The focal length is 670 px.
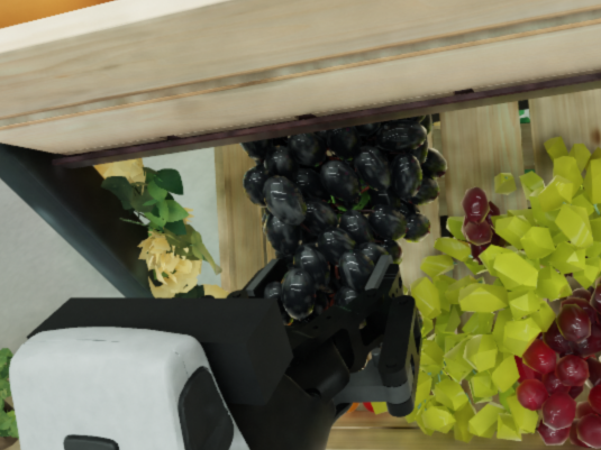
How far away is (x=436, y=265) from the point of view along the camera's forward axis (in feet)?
1.785

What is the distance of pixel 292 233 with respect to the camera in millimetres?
368

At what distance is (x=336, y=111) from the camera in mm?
309

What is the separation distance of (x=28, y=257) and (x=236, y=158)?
6.088ft

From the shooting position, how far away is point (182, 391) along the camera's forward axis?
201 mm

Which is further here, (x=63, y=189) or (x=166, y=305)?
(x=63, y=189)

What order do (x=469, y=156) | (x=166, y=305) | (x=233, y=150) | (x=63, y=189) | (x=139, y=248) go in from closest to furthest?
(x=166, y=305) < (x=63, y=189) < (x=139, y=248) < (x=233, y=150) < (x=469, y=156)

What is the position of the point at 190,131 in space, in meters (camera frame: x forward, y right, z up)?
(0.334, -0.055, 0.046)

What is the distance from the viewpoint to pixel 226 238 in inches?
19.37

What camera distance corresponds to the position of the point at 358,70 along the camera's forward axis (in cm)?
24.7

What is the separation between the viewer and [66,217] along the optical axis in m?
0.381

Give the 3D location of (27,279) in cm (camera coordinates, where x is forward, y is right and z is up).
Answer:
(210.7, -84.3, -17.0)

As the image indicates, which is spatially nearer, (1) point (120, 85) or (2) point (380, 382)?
(1) point (120, 85)

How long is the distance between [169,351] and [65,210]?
0.676ft

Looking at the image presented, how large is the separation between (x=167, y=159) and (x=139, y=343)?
208.3cm

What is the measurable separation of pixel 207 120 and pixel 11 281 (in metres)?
2.023

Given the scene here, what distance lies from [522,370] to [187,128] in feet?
0.833

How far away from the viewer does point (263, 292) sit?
0.381 meters

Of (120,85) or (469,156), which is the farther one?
(469,156)

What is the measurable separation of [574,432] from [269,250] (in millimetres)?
268

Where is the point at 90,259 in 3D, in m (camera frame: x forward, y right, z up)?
(0.415, -0.128, -0.021)

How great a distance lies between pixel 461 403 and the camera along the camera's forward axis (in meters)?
0.441

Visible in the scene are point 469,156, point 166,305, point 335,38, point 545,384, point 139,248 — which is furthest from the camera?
point 469,156
